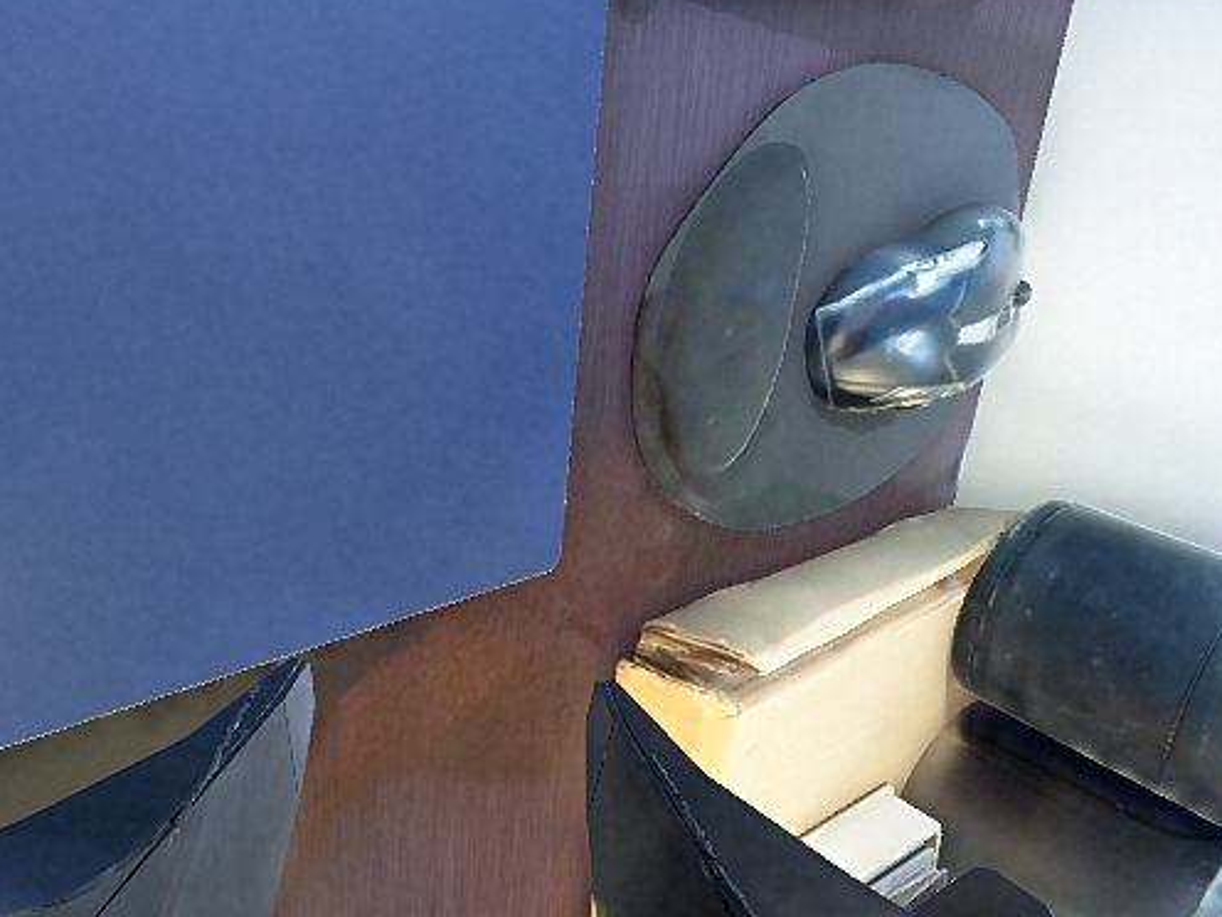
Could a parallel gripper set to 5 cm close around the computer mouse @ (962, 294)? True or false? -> False.
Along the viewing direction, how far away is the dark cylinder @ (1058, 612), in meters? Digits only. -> 0.407
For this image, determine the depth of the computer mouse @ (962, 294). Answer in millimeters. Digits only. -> 379
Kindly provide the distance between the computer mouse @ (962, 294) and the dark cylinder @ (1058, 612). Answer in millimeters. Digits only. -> 135
